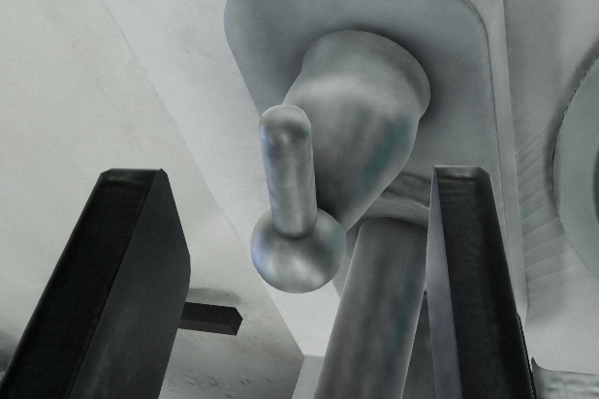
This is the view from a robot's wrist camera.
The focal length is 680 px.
Are the gripper and the tap spout aligned to within 1 inch?
A: Yes
B: No
Answer:
B: No
To get my fingers lined up with the faucet handle seen at (347, 98), which way and how far do I move sideways (inches)?
Answer:
0.2 inches to the right.
What's the approach distance from the fingertips to the faucet handle seen at (347, 98)?
A: 1.5 inches
B: 2.7 inches
C: 0.9 inches
Answer:
A: 1.5 inches
Give me the side offset to the spot at pixel (265, 255), measured from the fingertips. I need it in inches.
Answer:
0.3 inches to the left.
Give the depth of the tap spout relative to the camera.
A: 3.5 inches
B: 5.6 inches
Answer:
B: 5.6 inches
In the approach direction, what's the distance between the fingertips and the spot at pixel (265, 255) (inches)?
Answer:
0.5 inches.
